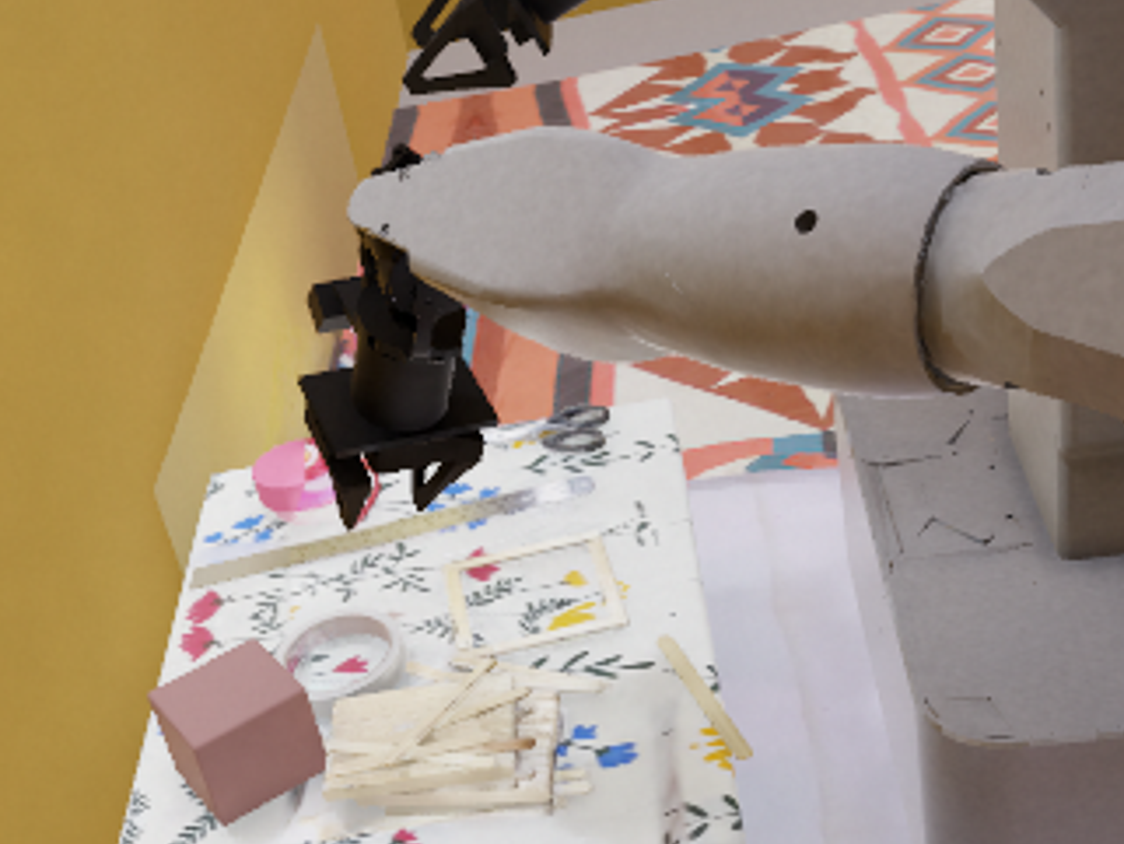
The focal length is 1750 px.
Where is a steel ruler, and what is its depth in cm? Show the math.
Pixel: (278, 562)
Endpoints: (192, 579), (594, 482)
Apparent size = √((594 − 192)² + (579 − 482)²) = 414 px
Physical size ≈ 32.3 cm
Distance = focal length × physical size / apparent size = 1750 × 32.3 / 414 = 136.5 cm
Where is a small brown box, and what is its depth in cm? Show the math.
Pixel: (232, 712)
Endpoints: (205, 662), (277, 797)
Apparent size = √((277 − 205)² + (797 − 662)²) = 153 px
Physical size ≈ 10.2 cm
Distance = focal length × physical size / apparent size = 1750 × 10.2 / 153 = 116.7 cm
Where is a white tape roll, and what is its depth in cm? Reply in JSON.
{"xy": [379, 681], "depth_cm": 119.1}
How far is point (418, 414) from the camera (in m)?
0.996
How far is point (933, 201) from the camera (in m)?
0.680
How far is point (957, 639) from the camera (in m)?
1.064
